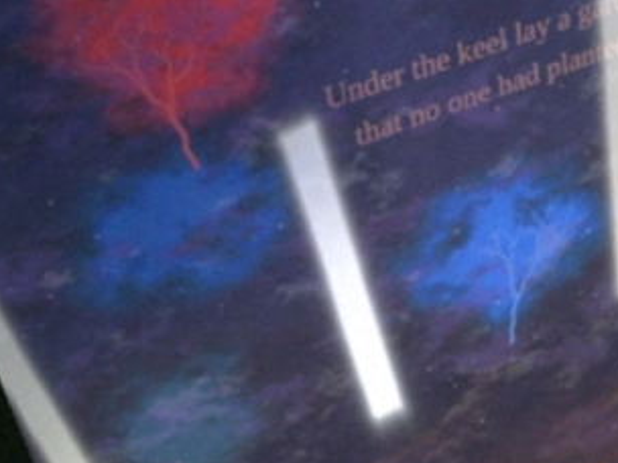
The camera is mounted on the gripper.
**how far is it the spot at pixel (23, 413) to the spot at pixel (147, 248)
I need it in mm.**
approx 30 millimetres

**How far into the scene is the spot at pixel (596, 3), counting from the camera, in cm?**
The depth is 19 centimetres.

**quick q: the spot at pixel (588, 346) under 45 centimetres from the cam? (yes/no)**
yes

